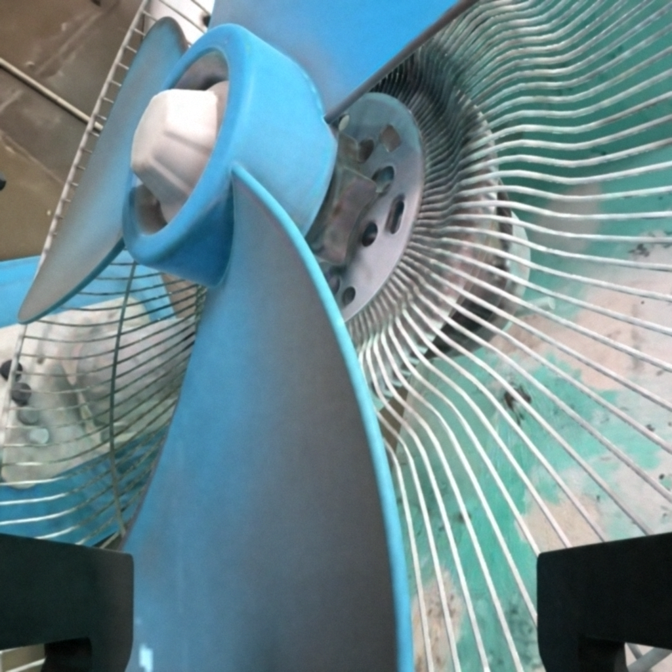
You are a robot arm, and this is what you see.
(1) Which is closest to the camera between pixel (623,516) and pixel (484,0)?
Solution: pixel (484,0)
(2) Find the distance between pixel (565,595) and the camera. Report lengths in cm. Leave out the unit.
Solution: 7.5
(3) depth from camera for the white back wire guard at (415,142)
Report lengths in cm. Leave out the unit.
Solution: 19.3
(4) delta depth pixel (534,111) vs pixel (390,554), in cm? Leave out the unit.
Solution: 7.8
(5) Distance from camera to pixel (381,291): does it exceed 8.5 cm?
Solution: Yes.
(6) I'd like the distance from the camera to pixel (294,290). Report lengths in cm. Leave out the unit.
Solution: 11.9
